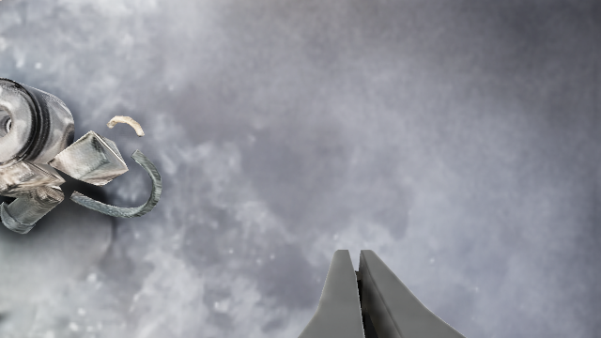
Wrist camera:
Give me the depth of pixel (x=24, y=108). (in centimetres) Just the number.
23.4
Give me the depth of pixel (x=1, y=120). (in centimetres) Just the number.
24.7
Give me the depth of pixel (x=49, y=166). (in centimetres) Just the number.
25.5
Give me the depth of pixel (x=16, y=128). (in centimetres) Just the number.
23.3
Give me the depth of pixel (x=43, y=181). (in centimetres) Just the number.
24.6
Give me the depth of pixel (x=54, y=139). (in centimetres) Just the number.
24.6
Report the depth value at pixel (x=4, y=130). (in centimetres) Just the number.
25.0
